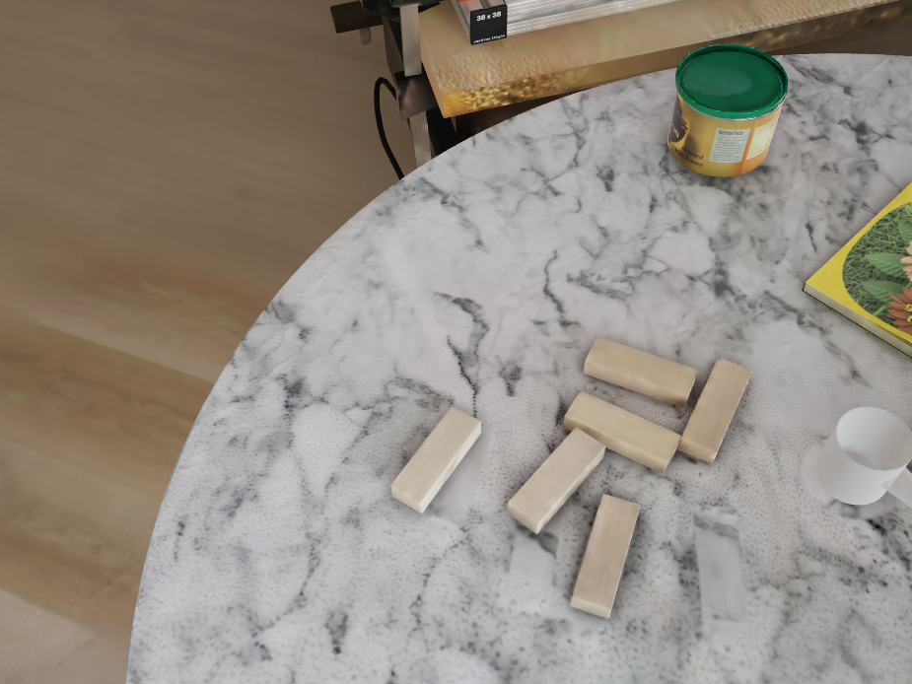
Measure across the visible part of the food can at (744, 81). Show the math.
Physical size ≈ 8.7 cm
Opposite edges: (675, 81), (787, 81)
Size in pixels = 787 - 675 = 112 px
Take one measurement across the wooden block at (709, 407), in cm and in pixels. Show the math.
Physical size ≈ 2.5 cm
Opposite edges: (697, 402), (732, 417)
Size in pixels = √((732 - 697)² + (417 - 402)²) = 38 px
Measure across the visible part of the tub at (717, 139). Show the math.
Physical size ≈ 8.3 cm
Opposite edges: (668, 134), (773, 132)
Size in pixels = √((773 - 668)² + (134 - 132)²) = 105 px
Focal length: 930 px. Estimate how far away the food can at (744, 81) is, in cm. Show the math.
Distance = focal length · physical size / size in pixels = 930 · 8.7 / 112 = 72.2 cm
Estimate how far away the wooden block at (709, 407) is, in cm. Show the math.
Distance = focal length · physical size / size in pixels = 930 · 2.5 / 38 = 61.2 cm
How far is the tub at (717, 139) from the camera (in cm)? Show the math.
Distance = focal length · physical size / size in pixels = 930 · 8.3 / 105 = 73.5 cm
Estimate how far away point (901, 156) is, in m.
0.775
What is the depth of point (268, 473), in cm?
64.9
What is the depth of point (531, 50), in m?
0.933
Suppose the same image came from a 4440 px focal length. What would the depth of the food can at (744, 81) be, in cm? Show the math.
Distance = focal length · physical size / size in pixels = 4440 · 8.7 / 112 = 344.9 cm
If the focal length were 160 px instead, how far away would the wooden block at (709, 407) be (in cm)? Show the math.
Distance = focal length · physical size / size in pixels = 160 · 2.5 / 38 = 10.5 cm
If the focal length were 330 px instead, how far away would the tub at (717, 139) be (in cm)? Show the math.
Distance = focal length · physical size / size in pixels = 330 · 8.3 / 105 = 26.1 cm
